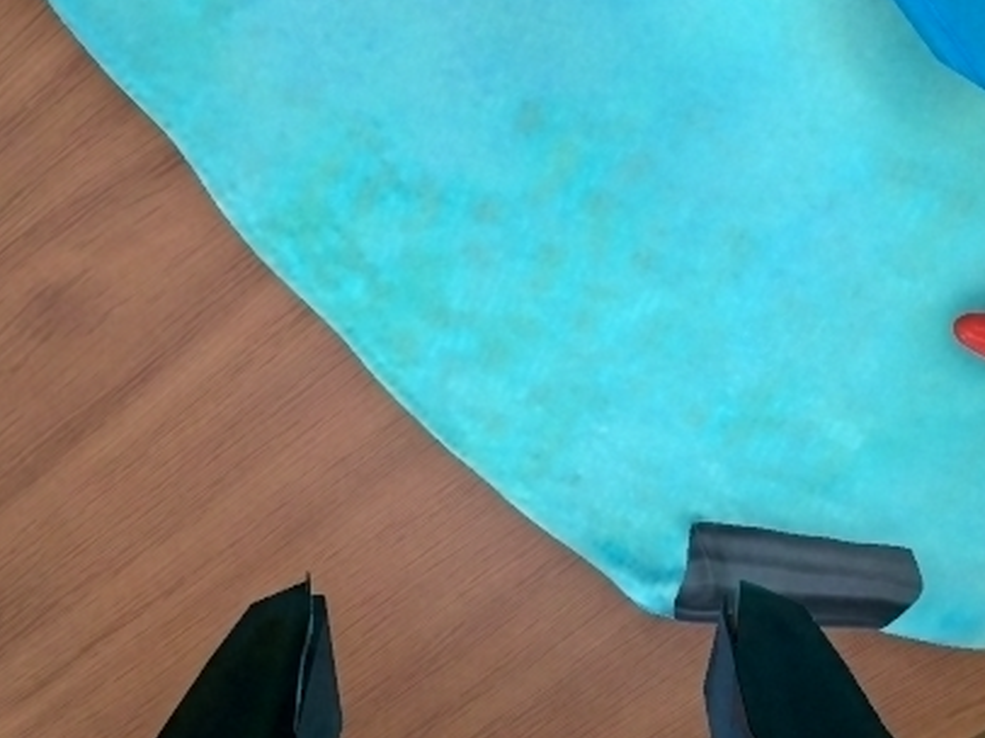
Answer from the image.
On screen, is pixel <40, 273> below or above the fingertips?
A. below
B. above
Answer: B. above
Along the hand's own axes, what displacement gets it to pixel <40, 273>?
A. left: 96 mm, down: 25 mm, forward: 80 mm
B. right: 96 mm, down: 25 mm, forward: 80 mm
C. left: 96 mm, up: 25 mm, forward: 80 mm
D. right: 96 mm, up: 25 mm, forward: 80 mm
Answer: C. left: 96 mm, up: 25 mm, forward: 80 mm
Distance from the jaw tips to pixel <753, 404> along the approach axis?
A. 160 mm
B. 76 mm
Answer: B. 76 mm
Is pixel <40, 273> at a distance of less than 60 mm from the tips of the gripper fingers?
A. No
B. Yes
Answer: A. No
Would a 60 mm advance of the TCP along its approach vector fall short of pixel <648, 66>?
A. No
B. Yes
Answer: B. Yes
